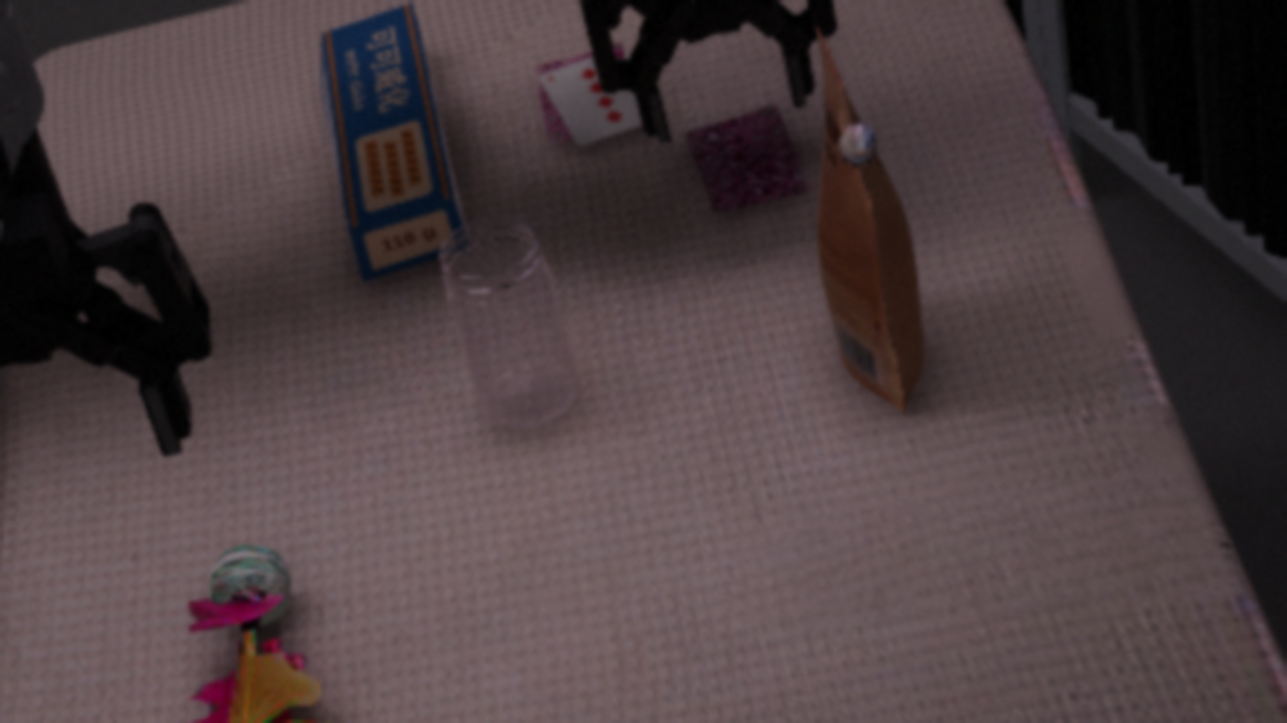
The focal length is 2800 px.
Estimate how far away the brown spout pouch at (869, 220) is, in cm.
140.0
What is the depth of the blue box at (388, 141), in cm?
177.7
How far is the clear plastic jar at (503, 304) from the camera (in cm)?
149.8
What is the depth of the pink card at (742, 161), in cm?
162.9
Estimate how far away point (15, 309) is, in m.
1.01
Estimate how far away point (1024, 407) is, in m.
1.44
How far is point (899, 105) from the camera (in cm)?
165.8
